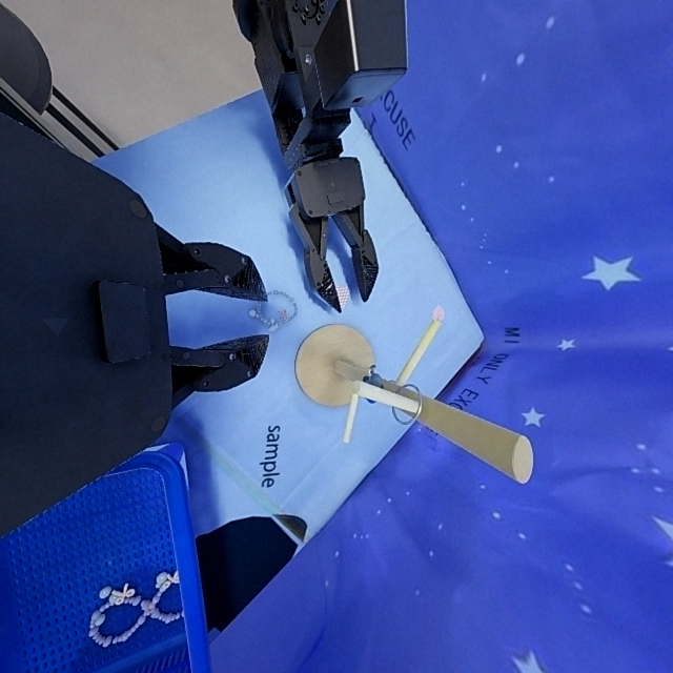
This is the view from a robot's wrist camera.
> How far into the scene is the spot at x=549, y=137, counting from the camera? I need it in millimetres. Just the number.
208
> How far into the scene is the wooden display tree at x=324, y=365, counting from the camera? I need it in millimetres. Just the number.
343
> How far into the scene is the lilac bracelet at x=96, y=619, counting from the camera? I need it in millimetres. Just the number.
254
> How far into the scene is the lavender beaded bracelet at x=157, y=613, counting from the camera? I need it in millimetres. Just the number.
272
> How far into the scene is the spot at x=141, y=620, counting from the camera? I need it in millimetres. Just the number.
266
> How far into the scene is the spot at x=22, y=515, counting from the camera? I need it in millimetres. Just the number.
41
